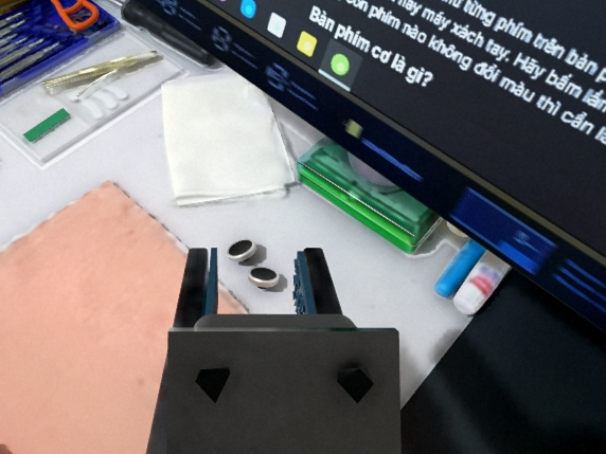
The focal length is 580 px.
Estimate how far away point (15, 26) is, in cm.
44.9
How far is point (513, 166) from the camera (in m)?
0.155
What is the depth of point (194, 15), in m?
0.223
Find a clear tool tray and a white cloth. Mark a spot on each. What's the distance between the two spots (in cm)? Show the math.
Clear tool tray: at (37, 121), depth ≈ 38.8 cm
White cloth: at (202, 119), depth ≈ 38.6 cm
Difference in the image plane ≈ 11.1 cm
Depth difference = 38.8 − 38.6 = 0.2 cm
Distance = √(difference in the image plane² + depth difference²) = √(11.1² + 0.2²) = 11.1 cm
